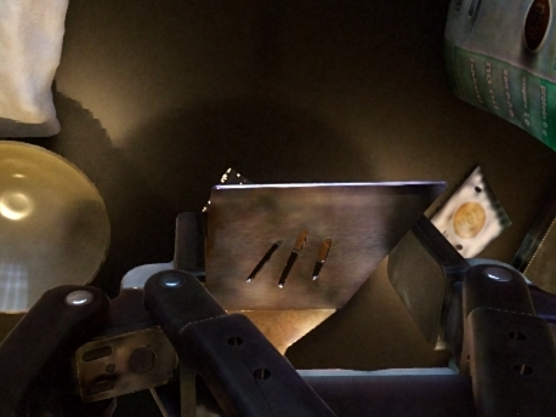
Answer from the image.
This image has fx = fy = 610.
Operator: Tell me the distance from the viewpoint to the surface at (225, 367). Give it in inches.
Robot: 3.6 inches
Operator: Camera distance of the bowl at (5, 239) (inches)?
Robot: 21.4 inches
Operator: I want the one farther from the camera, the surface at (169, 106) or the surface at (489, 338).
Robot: The surface at (169, 106)
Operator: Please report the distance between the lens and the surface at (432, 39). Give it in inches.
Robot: 22.3 inches
